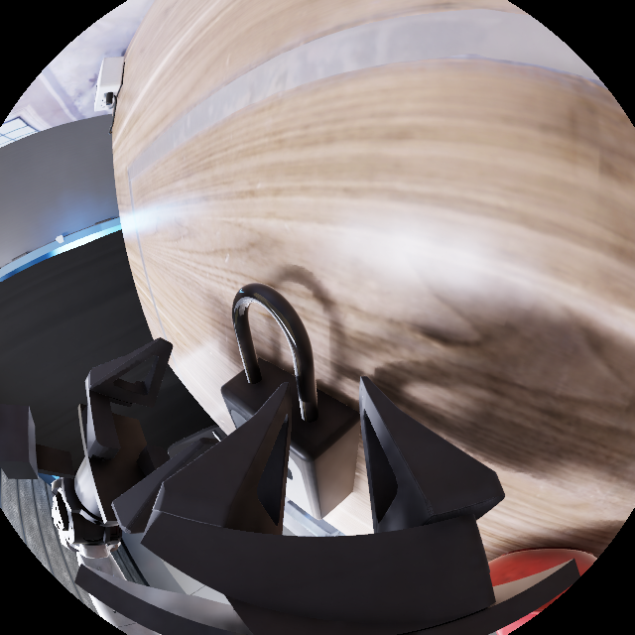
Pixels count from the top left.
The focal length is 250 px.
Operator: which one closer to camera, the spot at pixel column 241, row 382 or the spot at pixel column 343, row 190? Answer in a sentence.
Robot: Of the spot at pixel column 241, row 382 and the spot at pixel column 343, row 190, the shallower in depth is the spot at pixel column 343, row 190.
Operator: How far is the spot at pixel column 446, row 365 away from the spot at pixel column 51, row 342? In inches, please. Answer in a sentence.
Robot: The Euclidean distance from the spot at pixel column 446, row 365 to the spot at pixel column 51, row 342 measures 79.7 in.
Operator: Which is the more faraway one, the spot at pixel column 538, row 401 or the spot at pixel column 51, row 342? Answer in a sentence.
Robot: When the spot at pixel column 538, row 401 and the spot at pixel column 51, row 342 are compared by camera distance, the farther is the spot at pixel column 51, row 342.
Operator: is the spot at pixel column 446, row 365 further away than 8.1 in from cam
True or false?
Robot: false
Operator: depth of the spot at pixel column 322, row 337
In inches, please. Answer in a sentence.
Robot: In this image, the depth of the spot at pixel column 322, row 337 is roughly 5.1 in.
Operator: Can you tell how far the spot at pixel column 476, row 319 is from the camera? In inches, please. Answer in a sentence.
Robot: The estimated depth of the spot at pixel column 476, row 319 from the camera is 2.9 in.
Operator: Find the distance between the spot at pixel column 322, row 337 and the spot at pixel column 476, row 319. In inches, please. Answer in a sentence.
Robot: Between the spot at pixel column 322, row 337 and the spot at pixel column 476, row 319, the distance is 3.0 in.
